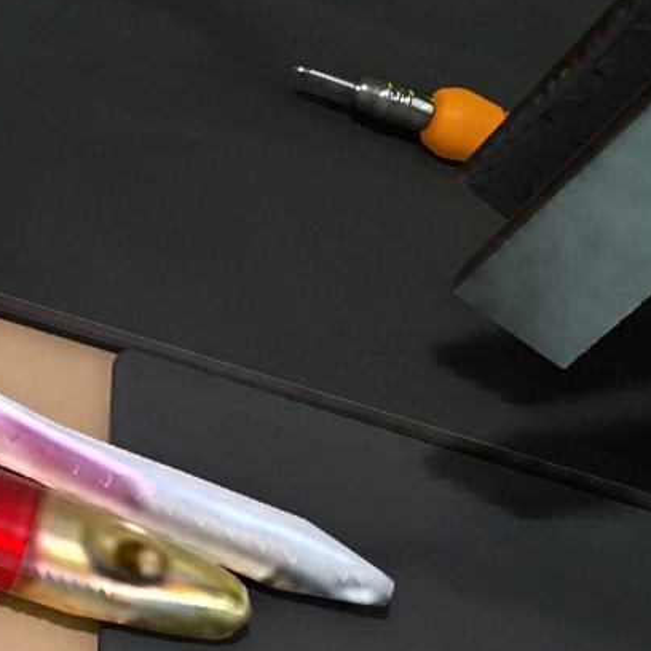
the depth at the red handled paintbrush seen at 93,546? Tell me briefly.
0.29 m, roughly.

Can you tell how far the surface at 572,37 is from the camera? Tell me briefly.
0.53 m or so.

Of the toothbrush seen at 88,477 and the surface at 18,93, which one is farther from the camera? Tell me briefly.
That would be the surface at 18,93.

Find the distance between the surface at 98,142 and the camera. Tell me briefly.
Maybe 0.39 m.

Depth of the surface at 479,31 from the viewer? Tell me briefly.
I'd estimate 0.51 m.

